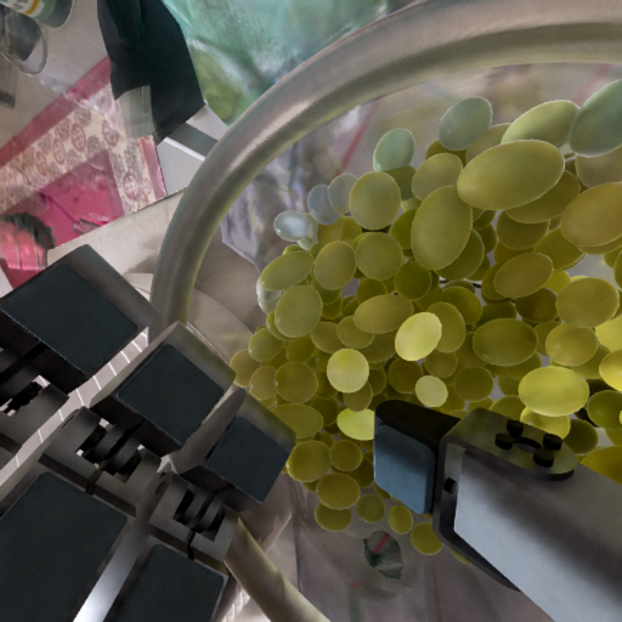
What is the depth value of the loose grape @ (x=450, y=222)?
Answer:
roughly 10.0 centimetres
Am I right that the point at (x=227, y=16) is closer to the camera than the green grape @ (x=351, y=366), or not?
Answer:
no
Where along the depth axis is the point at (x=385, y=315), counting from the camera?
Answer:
roughly 12.2 centimetres
